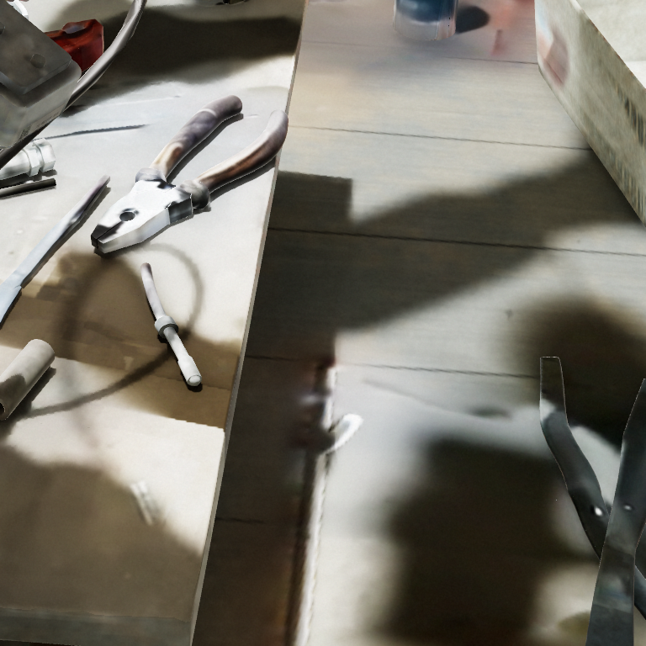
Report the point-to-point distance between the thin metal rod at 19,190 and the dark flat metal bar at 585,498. About 43.4 centimetres.
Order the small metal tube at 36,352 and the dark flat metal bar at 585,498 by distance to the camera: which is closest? The small metal tube.
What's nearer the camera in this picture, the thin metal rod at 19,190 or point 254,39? The thin metal rod at 19,190.
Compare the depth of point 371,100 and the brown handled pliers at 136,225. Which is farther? Point 371,100.
